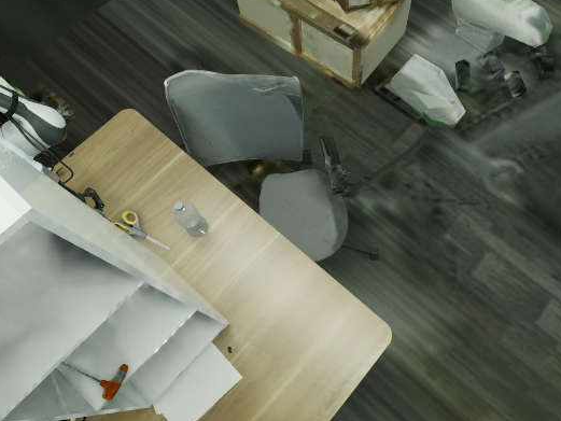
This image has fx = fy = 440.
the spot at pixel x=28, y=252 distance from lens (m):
0.80
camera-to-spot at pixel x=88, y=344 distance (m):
1.03
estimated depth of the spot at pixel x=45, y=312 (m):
0.76
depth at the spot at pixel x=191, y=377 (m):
1.28
